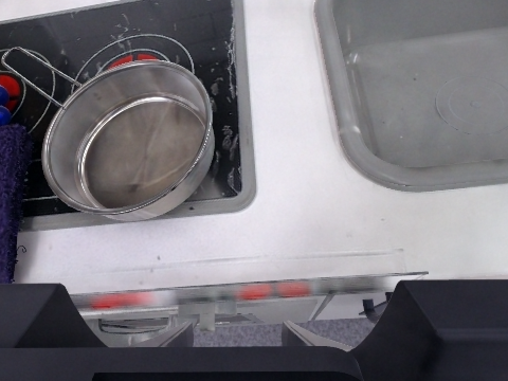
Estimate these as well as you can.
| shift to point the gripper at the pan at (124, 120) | left: 0.075 meters, up: 0.062 meters |
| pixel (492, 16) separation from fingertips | 0.320 meters |
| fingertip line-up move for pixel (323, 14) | right: 0.060 meters, up: 0.123 meters |
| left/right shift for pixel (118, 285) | left: 0.066 meters |
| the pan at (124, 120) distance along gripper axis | 0.116 meters |
